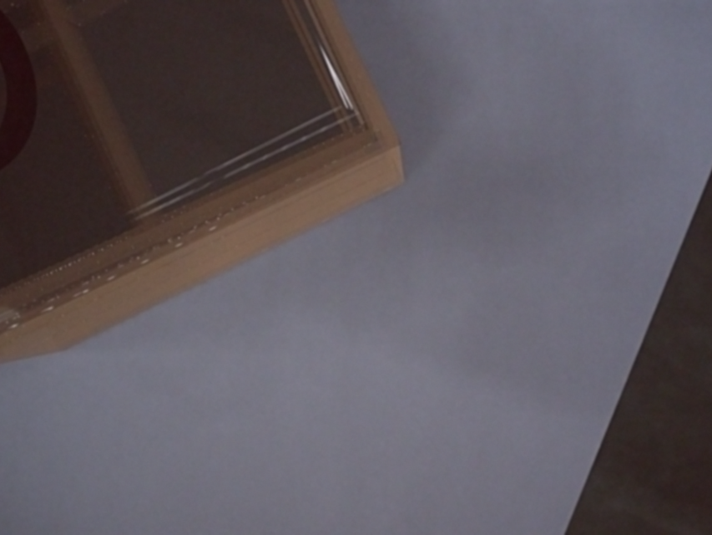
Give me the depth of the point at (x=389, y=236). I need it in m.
0.323
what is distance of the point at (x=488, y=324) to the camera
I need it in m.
0.320
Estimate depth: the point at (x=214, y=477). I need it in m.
0.326
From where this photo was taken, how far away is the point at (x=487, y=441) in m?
0.320
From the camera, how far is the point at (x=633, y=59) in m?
0.318
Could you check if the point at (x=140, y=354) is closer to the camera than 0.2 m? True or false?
False.
